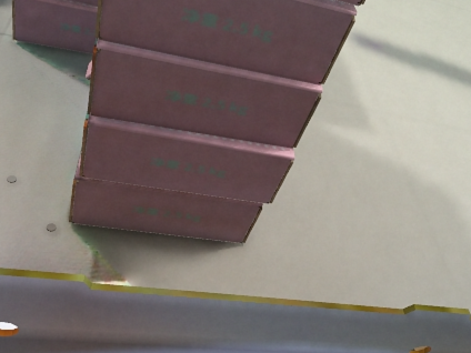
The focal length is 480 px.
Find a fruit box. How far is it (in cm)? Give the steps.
Position in the image: (280, 102)
Edges: (91, 75), (308, 121)
Size in pixels = sqrt((308 - 91)**2 + (121 - 75)**2) = 222 px
Actual size ~ 24.9 cm
Distance from the camera = focal length * actual size / size in pixels = 480 * 24.9 / 222 = 53.8 cm
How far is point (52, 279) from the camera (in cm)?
17.2
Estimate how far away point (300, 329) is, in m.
0.219
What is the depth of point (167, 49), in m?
0.493
